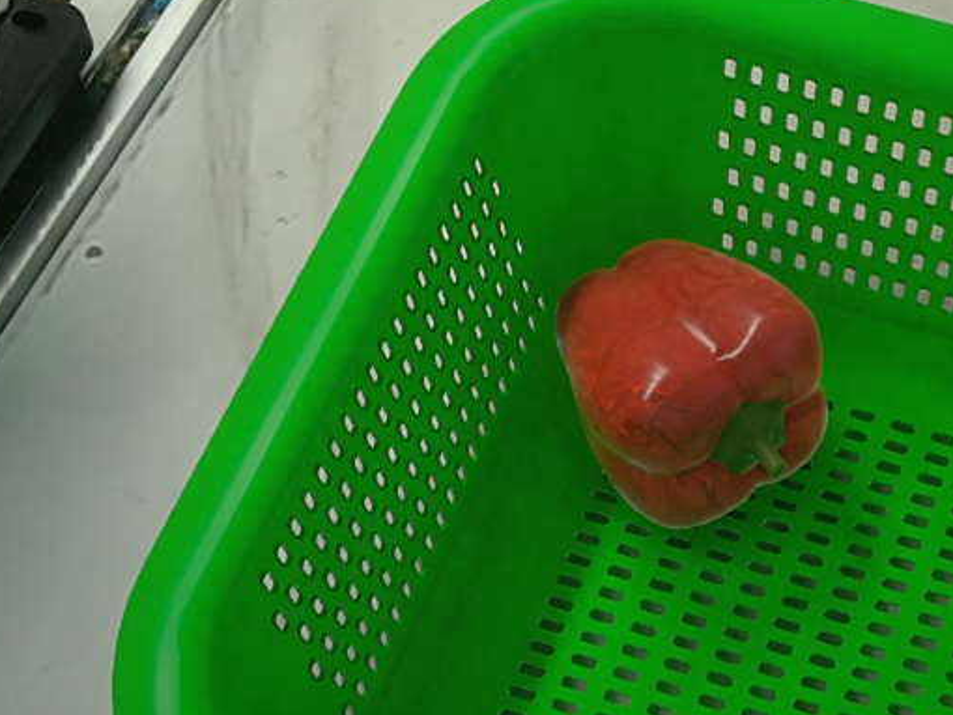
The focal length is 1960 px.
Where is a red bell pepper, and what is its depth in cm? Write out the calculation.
Position in the image: (694, 391)
Opposite edges: (635, 248), (754, 487)
Size in pixels = √((754 - 635)² + (487 - 248)²) = 267 px
Real size ≈ 7.1 cm
Distance from the camera = focal length × real size / size in pixels = 1960 × 7.1 / 267 = 52.1 cm
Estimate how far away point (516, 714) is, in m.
0.503
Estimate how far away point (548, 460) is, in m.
0.533
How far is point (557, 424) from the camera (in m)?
0.538
